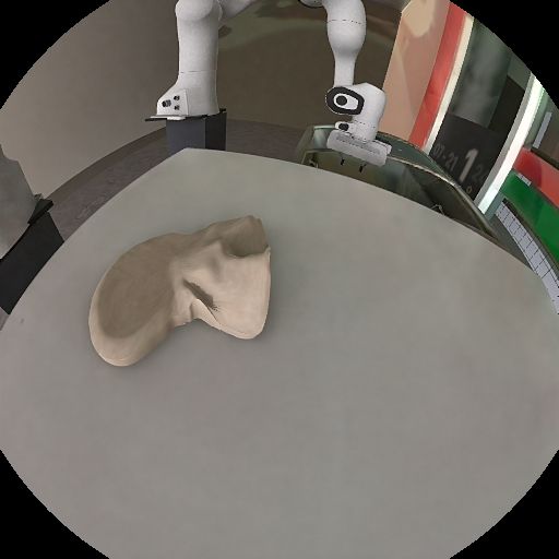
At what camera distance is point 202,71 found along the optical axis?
39.3cm

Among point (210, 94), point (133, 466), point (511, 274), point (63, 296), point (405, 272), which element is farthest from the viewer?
point (210, 94)

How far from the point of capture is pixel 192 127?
1.648ft

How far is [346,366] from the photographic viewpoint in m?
0.115

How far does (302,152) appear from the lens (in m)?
0.713

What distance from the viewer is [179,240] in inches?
5.70

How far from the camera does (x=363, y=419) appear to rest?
0.313ft

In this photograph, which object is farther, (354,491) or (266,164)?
(266,164)

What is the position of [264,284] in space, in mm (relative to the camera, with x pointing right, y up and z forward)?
(-7, -2, 113)

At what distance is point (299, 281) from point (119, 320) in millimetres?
115

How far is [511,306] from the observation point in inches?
6.78

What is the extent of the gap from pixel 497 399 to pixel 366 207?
23.4cm

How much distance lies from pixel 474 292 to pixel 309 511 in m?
0.238

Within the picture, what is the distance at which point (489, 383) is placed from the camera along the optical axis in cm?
10.7

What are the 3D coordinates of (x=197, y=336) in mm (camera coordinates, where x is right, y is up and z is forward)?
(-46, -32, 116)

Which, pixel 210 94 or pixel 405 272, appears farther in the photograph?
pixel 210 94

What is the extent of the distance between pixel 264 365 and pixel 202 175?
230mm

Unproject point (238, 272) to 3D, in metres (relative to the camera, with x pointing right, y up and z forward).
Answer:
(-0.022, 0.004, 0.117)

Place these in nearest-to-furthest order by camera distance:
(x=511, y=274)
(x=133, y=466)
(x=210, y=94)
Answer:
(x=133, y=466)
(x=511, y=274)
(x=210, y=94)

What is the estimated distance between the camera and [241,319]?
0.380 feet

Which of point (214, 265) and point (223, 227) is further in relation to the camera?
point (223, 227)

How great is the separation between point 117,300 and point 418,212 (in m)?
0.348
